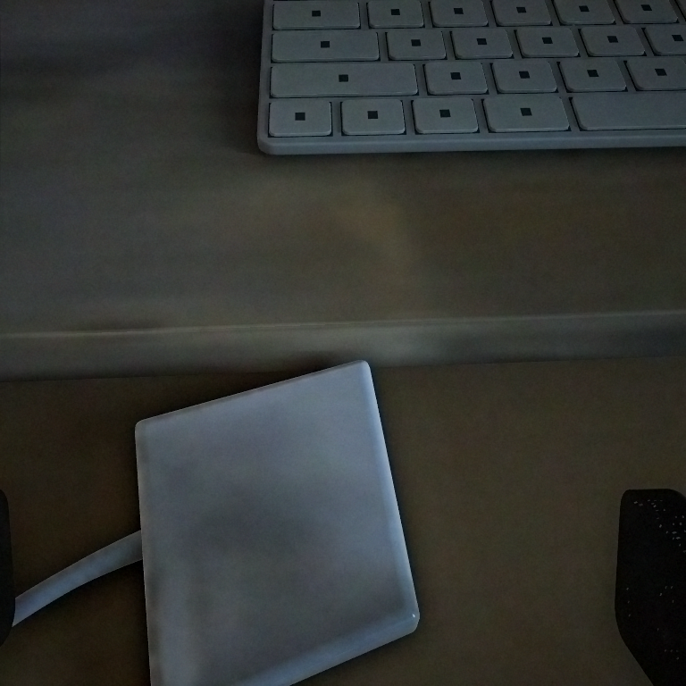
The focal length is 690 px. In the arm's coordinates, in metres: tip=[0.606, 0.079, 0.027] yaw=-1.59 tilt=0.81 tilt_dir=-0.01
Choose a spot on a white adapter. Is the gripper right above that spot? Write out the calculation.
White adapter: at (315, 527)
Spot straight below the gripper: (317, 550)
Gap right in the picture: about -0.001 m
Gap up in the picture: about 0.004 m
Picture right, in the arm's axes = (cos(yaw), sin(yaw)) = (cos(-1.59), sin(-1.59)) = (-0.019, -1.000)
Picture up, in the arm's axes = (-sin(yaw), cos(yaw)) = (1.000, -0.019)
Move = gap right * picture right + gap up * picture up = -0.001 * (-0.019, -1.000) + 0.004 * (1.000, -0.019) = (0.004, 0.001) m
Target = tip + move = (0.606, 0.079) + (0.004, 0.001) = (0.610, 0.080) m
Length of the move = sqrt(0.004^2 + 0.001^2) = 0.004 m
Lined up (within 0.02 m)? 0.004 < 0.02, so yes
